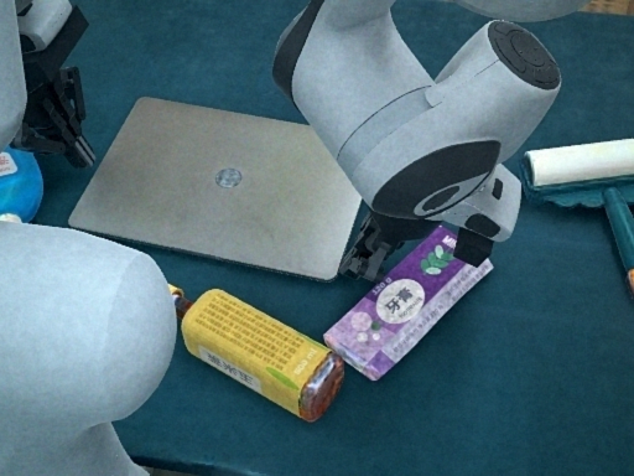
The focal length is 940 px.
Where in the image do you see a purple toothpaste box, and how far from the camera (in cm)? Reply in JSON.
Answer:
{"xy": [442, 285], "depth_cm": 94.7}

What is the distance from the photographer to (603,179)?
3.332 ft

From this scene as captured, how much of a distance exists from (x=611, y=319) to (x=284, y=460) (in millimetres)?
356

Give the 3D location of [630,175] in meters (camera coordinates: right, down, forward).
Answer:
(0.339, -0.067, 1.018)

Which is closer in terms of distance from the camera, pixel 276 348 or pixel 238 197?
pixel 276 348

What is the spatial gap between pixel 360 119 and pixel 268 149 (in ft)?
1.360

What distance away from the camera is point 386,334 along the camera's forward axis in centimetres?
91.5

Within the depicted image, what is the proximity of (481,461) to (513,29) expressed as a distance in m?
0.385

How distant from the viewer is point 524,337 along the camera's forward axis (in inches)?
36.70

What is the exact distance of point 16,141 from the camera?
97.8 centimetres

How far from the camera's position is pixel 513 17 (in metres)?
0.519

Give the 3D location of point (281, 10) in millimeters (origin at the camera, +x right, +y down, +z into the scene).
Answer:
(-47, -306, 1269)

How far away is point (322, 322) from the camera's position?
95.1cm

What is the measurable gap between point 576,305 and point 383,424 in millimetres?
239

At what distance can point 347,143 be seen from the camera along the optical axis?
0.691m

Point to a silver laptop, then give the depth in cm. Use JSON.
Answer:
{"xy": [212, 211], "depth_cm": 102.9}

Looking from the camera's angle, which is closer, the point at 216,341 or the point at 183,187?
the point at 216,341

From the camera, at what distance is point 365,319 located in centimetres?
92.7

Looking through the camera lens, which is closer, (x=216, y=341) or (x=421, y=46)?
(x=216, y=341)
